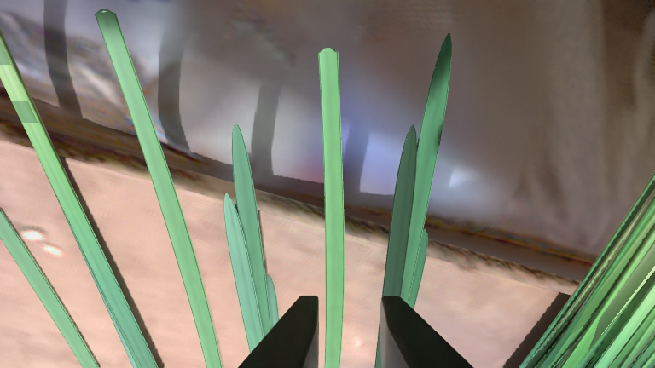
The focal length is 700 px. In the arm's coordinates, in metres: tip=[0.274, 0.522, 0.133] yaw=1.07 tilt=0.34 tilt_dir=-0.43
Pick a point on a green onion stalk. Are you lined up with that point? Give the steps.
Green onion stalk: pixel (132, 342)
Going straight down, the gripper lands at: (341, 135)
Offset right in the image ≈ -0.069 m
Offset up in the image ≈ -0.080 m
Image right, in the arm's axes = (cos(yaw), sin(yaw)) = (cos(1.07), sin(1.07)) = (0.480, 0.877)
Image up, in the arm's axes = (-sin(yaw), cos(yaw)) = (-0.877, 0.480)
Move = offset right × image right + offset up × image up = -0.069 × (0.480, 0.877) + (-0.080) × (-0.877, 0.480) = (0.037, -0.099) m
Goal = tip + move = (0.274, 0.522) + (0.037, -0.099) = (0.311, 0.423) m
Distance to move = √(0.037² + (-0.099)²) = 0.106 m
Lined up (within 0.02 m)? 0.106 ≥ 0.02, so no
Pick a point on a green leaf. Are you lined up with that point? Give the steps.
Green leaf: pixel (335, 285)
Going straight down, the gripper lands at: (341, 135)
Offset right in the image ≈ -0.002 m
Offset up in the image ≈ -0.049 m
Image right, in the arm's axes = (cos(yaw), sin(yaw)) = (cos(1.07), sin(1.07)) = (0.480, 0.877)
Image up, in the arm's axes = (-sin(yaw), cos(yaw)) = (-0.877, 0.480)
Move = offset right × image right + offset up × image up = -0.002 × (0.480, 0.877) + (-0.049) × (-0.877, 0.480) = (0.042, -0.025) m
Goal = tip + move = (0.274, 0.522) + (0.042, -0.025) = (0.316, 0.497) m
Distance to move = √(0.042² + (-0.025)²) = 0.049 m
Lined up (within 0.02 m)? 0.049 ≥ 0.02, so no
